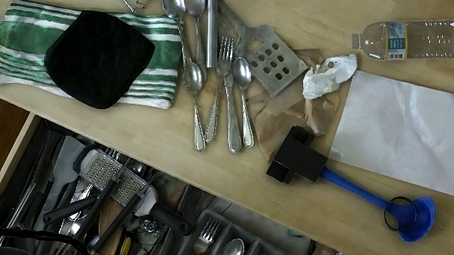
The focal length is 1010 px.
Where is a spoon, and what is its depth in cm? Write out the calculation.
Location: (244, 81)
Edge pixels: (241, 57), (244, 145)
Apparent size = √((244 − 241)² + (145 − 57)²) = 88 px
True size ≈ 16.2 cm
Depth = focal length × true size ÷ apparent size = 1010 × 16.2 ÷ 88 = 185.9 cm
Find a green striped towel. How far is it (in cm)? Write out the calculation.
Location: (24, 26)
Edge pixels: (34, 86), (42, 3)
Apparent size = √((42 − 34)² + (86 − 3)²) = 83 px
True size ≈ 15.6 cm
Depth = focal length × true size ÷ apparent size = 1010 × 15.6 ÷ 83 = 189.8 cm
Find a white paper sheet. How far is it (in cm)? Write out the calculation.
Location: (428, 133)
Edge pixels: (402, 180), (429, 88)
Apparent size = √((429 − 402)² + (180 − 88)²) = 96 px
True size ≈ 17.5 cm
Depth = focal length × true size ÷ apparent size = 1010 × 17.5 ÷ 96 = 184.1 cm
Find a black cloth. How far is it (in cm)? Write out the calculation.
Location: (102, 77)
Edge pixels: (68, 94), (125, 23)
Apparent size = √((125 − 68)² + (94 − 23)²) = 91 px
True size ≈ 16.7 cm
Depth = focal length × true size ÷ apparent size = 1010 × 16.7 ÷ 91 = 185.4 cm
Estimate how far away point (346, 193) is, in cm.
181.1
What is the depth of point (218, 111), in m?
1.849
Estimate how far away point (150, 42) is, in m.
1.855
